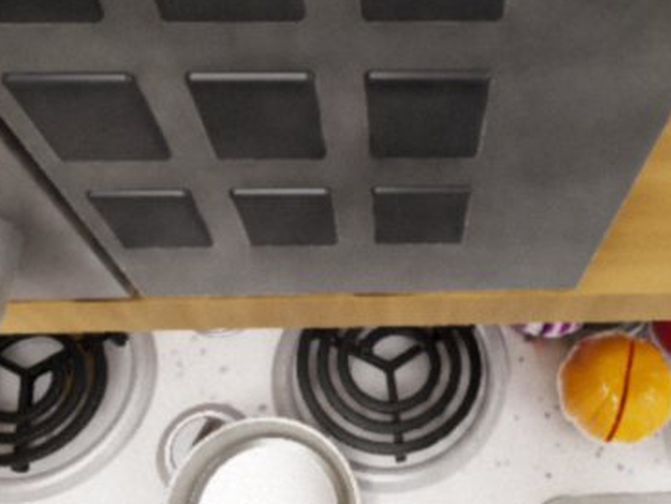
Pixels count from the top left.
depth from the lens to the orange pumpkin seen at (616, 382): 348 millimeters
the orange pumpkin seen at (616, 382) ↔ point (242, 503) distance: 209 millimeters
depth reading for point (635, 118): 80 millimeters
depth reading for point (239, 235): 107 millimeters
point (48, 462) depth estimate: 399 millimeters
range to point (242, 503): 374 millimeters
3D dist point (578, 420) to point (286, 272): 294 millimeters
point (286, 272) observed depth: 118 millimeters
